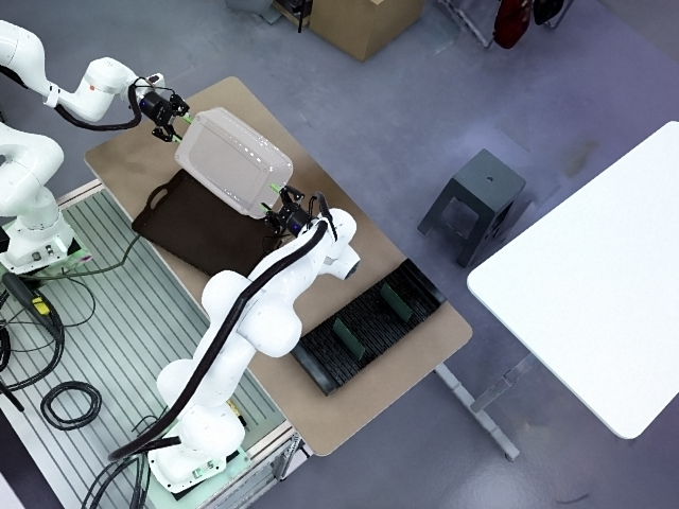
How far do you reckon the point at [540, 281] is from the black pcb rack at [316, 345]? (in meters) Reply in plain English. The distance is about 0.77 metres.
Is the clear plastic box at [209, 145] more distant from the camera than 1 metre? yes
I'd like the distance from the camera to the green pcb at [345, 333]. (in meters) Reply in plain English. Close to 1.88 metres.
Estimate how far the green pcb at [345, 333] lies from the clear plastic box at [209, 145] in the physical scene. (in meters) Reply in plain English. Somewhere around 0.66 metres.
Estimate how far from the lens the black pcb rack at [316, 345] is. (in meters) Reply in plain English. About 1.90 metres.
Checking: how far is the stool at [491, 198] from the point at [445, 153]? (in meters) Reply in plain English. About 0.74 metres apart.
